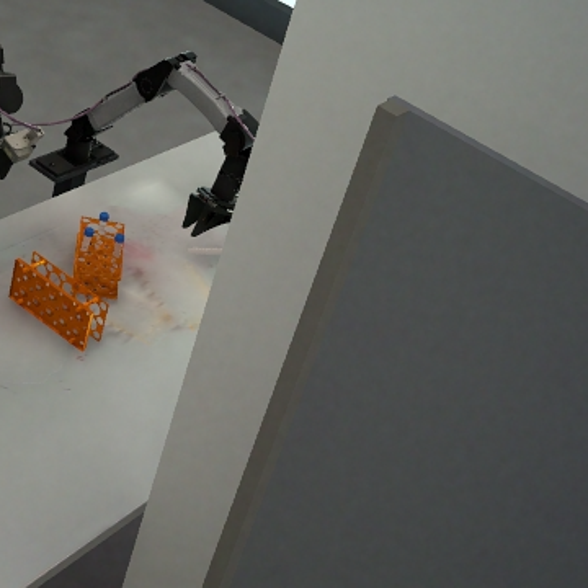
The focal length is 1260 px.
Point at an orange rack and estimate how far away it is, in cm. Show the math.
Location: (38, 278)
Edges: (14, 268), (101, 332)
Span in the image = √((101 - 14)² + (332 - 268)²) = 108 px
True span ≈ 22.7 cm
Depth = focal length × true span / span in the image = 1260 × 22.7 / 108 = 264.8 cm
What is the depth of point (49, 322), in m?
2.599
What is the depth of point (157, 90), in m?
2.821
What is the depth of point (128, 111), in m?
2.939
